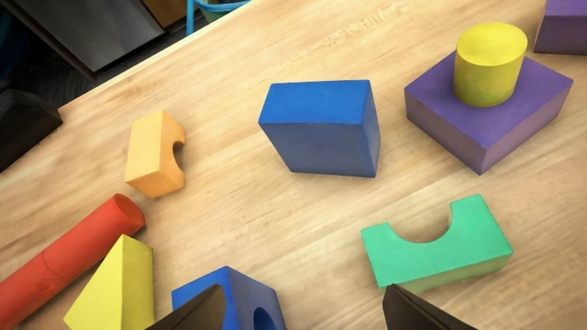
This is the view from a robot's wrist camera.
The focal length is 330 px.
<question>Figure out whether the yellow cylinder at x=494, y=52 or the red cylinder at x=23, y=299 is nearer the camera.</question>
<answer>The yellow cylinder.</answer>
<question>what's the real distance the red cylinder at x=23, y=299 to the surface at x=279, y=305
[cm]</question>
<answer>22.9 centimeters.</answer>
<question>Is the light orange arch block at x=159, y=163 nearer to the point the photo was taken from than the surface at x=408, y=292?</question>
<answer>No.</answer>
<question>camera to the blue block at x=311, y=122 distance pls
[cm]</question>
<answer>22.0 centimeters.</answer>
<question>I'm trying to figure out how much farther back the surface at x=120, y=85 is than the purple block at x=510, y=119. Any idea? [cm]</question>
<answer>24.8 centimeters.</answer>
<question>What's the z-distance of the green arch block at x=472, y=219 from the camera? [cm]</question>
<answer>19.3 centimeters.</answer>
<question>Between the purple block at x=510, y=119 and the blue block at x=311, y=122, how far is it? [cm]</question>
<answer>13.0 centimeters.</answer>
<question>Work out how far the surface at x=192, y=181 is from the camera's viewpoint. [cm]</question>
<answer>33.0 centimeters.</answer>
